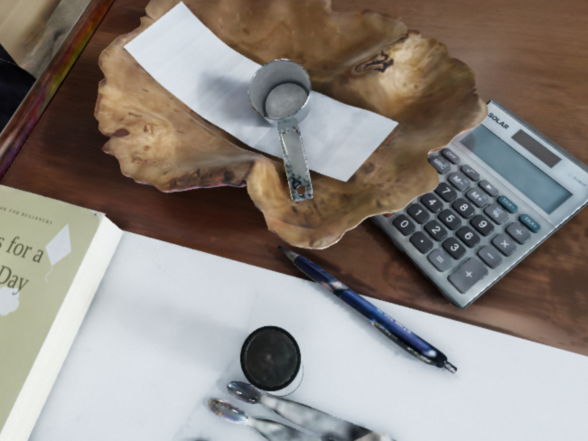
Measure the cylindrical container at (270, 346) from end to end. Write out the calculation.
Physical size ≈ 3.9 cm
Endpoints: (271, 325), (271, 394)
Size in the image = 394 - 325 = 69 px
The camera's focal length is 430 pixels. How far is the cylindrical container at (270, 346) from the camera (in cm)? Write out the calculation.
Depth = focal length · physical size / size in the image = 430 · 3.9 / 69 = 24.3 cm
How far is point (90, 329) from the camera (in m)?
0.322
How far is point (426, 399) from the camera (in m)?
0.276
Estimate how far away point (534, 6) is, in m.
0.420
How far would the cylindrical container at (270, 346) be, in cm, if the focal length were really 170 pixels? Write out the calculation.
Depth = focal length · physical size / size in the image = 170 · 3.9 / 69 = 9.6 cm
